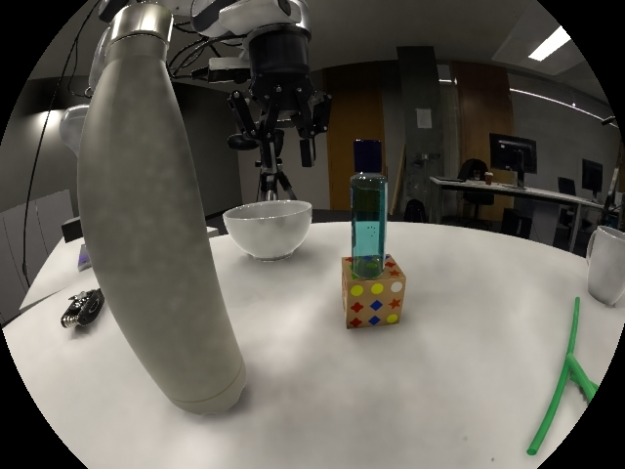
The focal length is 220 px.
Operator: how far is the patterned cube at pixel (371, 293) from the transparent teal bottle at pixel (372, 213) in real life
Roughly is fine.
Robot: 7 cm.
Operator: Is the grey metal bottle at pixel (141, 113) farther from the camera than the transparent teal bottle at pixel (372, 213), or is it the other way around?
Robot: The transparent teal bottle.
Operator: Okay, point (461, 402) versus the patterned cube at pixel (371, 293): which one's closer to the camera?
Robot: Point (461, 402).
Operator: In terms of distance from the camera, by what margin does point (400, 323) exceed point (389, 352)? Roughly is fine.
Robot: 3 cm.
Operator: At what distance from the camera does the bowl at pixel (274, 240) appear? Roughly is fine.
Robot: 32 cm.
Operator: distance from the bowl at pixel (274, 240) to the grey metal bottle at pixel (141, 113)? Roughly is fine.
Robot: 26 cm.
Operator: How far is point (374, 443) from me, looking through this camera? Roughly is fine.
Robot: 9 cm.
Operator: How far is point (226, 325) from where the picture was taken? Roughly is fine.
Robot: 12 cm.
